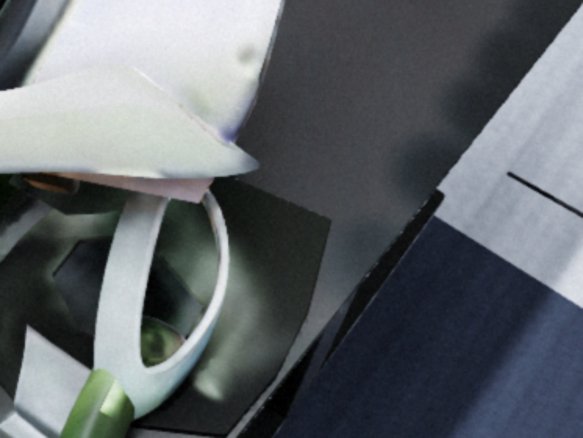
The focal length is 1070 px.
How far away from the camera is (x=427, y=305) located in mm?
1498

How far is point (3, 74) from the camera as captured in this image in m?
0.33

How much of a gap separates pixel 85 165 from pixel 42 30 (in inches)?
1.68

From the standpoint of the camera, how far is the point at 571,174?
5.451 ft

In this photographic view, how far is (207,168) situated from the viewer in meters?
0.32

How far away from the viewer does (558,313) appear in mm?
1527

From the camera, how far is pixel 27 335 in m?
0.45

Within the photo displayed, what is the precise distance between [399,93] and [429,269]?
969 mm

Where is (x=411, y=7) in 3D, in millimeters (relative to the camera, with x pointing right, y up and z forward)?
(67, 119, 615)

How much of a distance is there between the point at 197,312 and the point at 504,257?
1125mm

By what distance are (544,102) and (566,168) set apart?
4.90 inches

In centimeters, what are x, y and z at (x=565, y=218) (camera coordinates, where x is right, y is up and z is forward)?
(40.3, 0.0, 161.6)

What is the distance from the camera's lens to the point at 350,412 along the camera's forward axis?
4.576ft

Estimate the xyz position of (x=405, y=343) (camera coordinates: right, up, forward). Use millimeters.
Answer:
(154, -169, 1462)

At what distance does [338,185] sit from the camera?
54.2 cm

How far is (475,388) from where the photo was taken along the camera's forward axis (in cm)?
144.3

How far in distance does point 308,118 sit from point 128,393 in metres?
0.19
